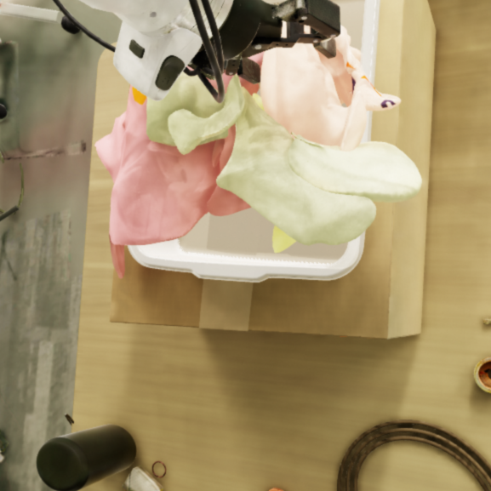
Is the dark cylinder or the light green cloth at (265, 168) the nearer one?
the light green cloth
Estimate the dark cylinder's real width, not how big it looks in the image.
around 3.4 in
